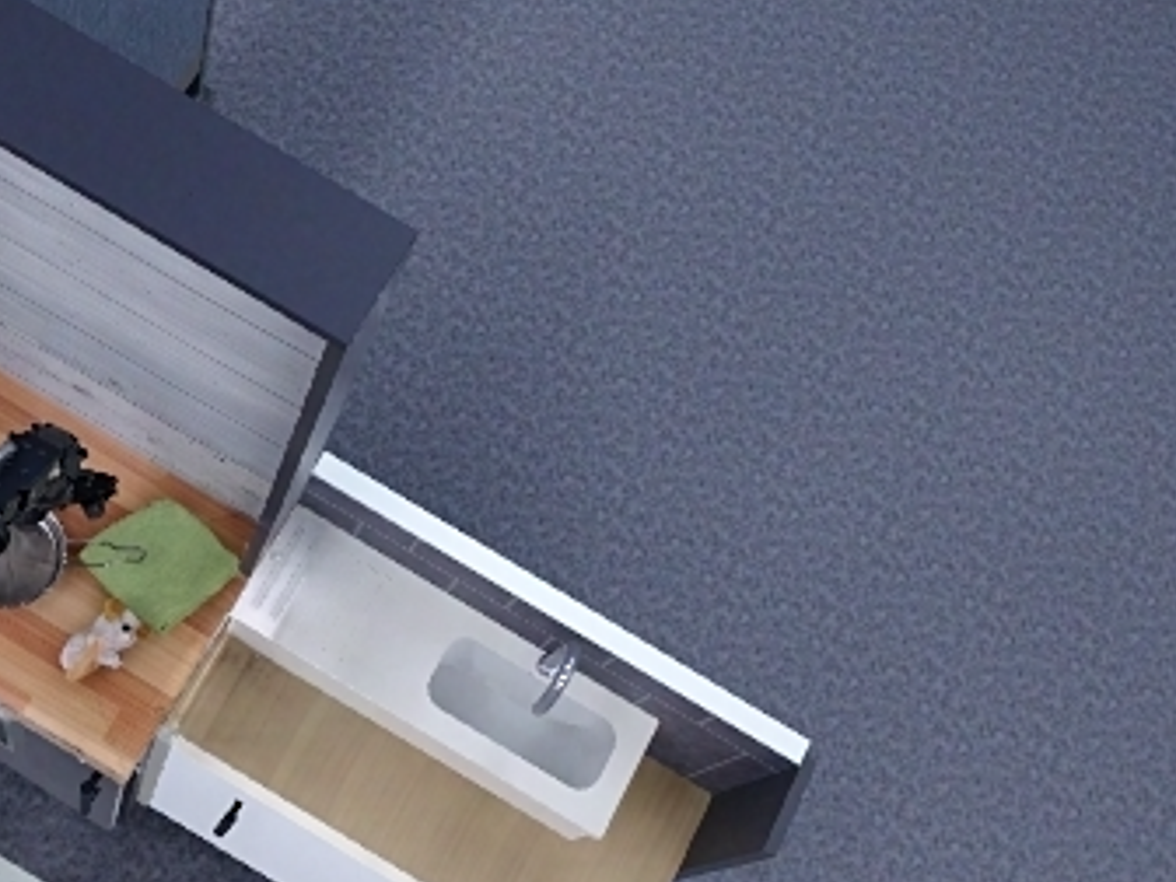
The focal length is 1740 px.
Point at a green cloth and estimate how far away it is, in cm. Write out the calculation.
Pixel: (183, 582)
Edges: (119, 521), (202, 605)
Size in the image = sqrt((202 - 119)^2 + (605 - 521)^2) = 118 px
Physical size ≈ 10.2 cm
Depth = focal length * physical size / size in the image = 1740 * 10.2 / 118 = 150.4 cm
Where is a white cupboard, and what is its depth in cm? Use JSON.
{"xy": [351, 876], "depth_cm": 166.1}
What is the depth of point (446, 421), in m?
2.250
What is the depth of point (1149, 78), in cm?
265.1
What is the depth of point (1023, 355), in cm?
243.8
